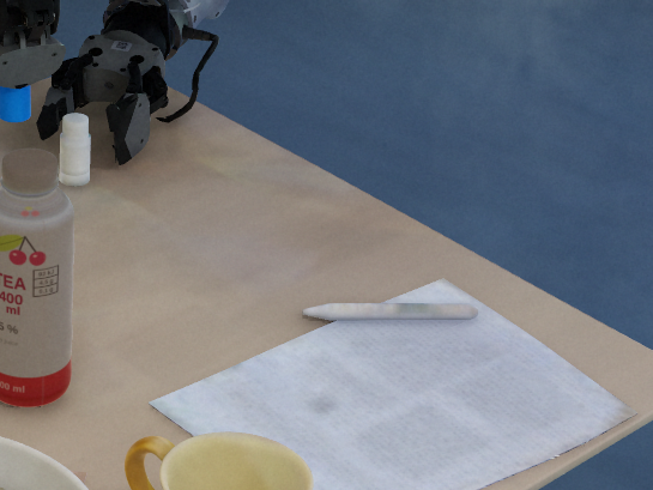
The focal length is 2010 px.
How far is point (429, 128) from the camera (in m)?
3.502
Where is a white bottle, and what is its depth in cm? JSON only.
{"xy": [36, 211], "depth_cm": 135.3}
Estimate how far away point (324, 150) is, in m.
3.411
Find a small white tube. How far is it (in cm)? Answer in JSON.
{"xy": [78, 159], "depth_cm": 170.1}
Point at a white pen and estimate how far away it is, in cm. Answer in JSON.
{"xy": [424, 313], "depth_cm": 154.7}
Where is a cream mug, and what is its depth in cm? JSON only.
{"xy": [210, 485], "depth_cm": 127.7}
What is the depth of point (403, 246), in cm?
165.4
